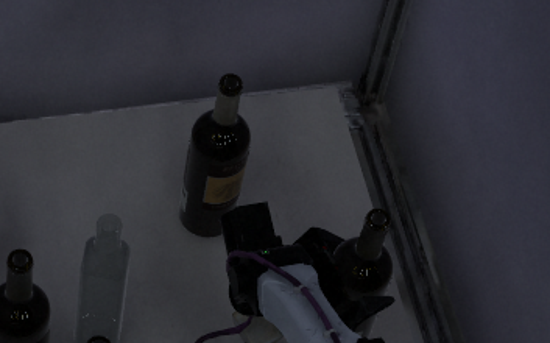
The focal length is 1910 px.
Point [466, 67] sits 2.36 m from the camera.
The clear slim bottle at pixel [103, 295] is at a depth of 2.24 m.
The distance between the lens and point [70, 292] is 2.40 m.
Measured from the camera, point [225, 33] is 2.54 m away.
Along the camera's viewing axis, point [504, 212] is 2.30 m out.
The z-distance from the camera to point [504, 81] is 2.25 m.
